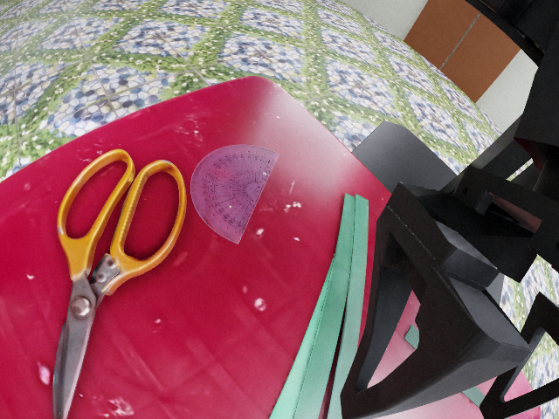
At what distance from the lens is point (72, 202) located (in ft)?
0.555

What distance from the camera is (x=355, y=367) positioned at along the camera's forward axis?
0.090 meters

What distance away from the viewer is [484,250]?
0.077 meters

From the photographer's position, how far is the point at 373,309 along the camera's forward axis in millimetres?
88

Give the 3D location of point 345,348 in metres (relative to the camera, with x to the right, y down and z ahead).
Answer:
(0.047, 0.099, 0.174)

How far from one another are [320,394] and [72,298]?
17.4 centimetres

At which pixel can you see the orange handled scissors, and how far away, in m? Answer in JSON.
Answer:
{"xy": [79, 334], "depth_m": 0.125}

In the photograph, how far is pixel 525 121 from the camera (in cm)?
6.8

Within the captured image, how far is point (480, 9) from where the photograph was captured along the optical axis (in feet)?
0.326

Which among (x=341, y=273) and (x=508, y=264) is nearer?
(x=508, y=264)

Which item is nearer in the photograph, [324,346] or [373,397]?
[373,397]

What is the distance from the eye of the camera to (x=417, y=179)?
2.256 ft

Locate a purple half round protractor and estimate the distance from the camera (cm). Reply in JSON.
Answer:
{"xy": [217, 178], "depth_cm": 21.8}

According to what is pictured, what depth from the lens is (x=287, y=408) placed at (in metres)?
0.145

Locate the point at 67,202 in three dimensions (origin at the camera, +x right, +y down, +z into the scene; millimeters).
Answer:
(-158, -6, 162)

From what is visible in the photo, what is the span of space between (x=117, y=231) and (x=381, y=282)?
16.3 centimetres

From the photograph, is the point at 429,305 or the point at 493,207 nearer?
the point at 429,305

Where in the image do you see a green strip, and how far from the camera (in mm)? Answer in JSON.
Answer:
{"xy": [360, 258], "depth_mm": 216}

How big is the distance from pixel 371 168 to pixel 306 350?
562mm

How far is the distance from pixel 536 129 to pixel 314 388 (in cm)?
18.5
